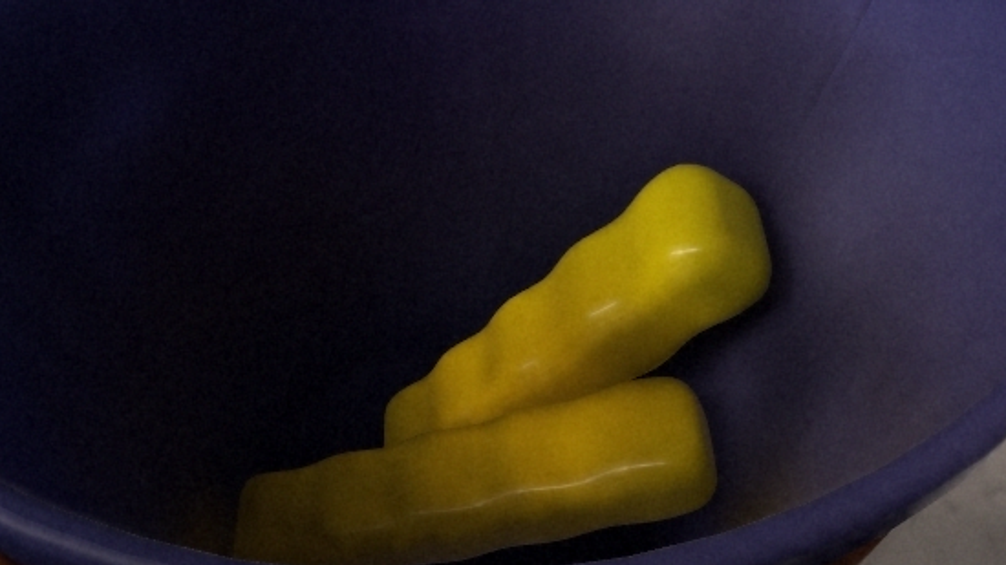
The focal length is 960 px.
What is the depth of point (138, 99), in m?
0.086
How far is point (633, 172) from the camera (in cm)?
10.2
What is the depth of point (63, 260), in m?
0.080
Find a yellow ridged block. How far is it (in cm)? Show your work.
Location: (425, 496)
Opposite edges: (236, 532), (711, 437)
Size in the image = √((711 − 236)² + (532 − 437)²) = 484 px
Actual size ≈ 5.2 cm
Distance from the camera = focal length × actual size ÷ size in the image = 960 × 5.2 ÷ 484 = 10.3 cm
